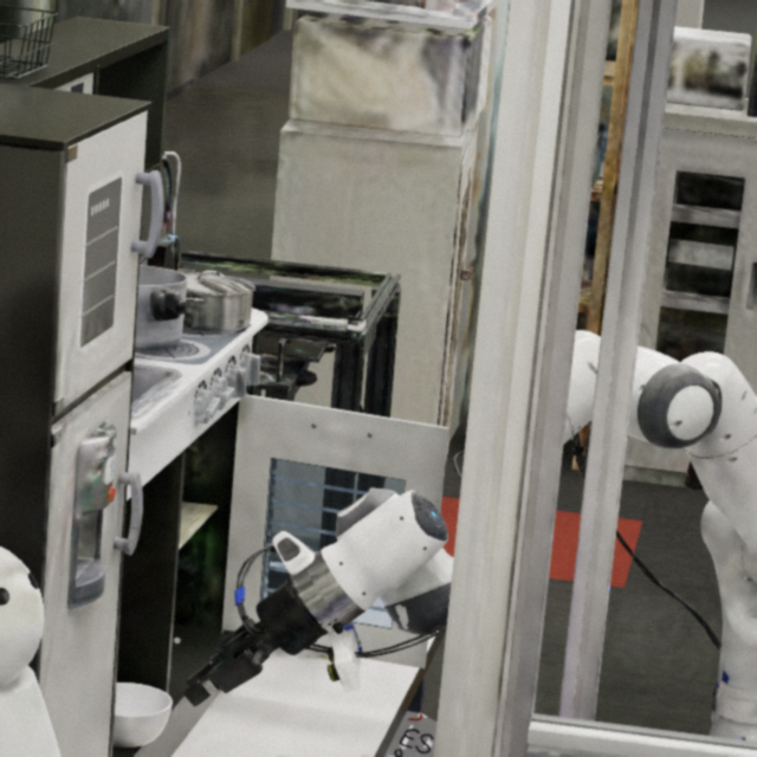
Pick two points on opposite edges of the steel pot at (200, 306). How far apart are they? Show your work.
Actual size ≈ 5.0 cm
Edge pixels: (218, 294), (219, 332)
Size in the image = √((219 − 218)² + (332 − 294)²) = 38 px
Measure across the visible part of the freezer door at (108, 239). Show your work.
Actual size ≈ 28.2 cm
Edge pixels: (106, 375), (110, 127)
Size in the image = √((110 − 106)² + (375 − 127)²) = 248 px
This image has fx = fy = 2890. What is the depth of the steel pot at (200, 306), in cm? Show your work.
Distance from the camera = focal length × actual size / size in the image = 2890 × 5.0 / 38 = 380.3 cm
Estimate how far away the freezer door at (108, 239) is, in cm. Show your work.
Distance from the camera = focal length × actual size / size in the image = 2890 × 28.2 / 248 = 328.6 cm
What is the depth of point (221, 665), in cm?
333.7
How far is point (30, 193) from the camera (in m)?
2.928
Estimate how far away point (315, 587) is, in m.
3.307
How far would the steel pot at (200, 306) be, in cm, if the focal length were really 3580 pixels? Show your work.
Distance from the camera = focal length × actual size / size in the image = 3580 × 5.0 / 38 = 471.1 cm
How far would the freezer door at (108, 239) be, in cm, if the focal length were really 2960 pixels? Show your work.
Distance from the camera = focal length × actual size / size in the image = 2960 × 28.2 / 248 = 336.6 cm
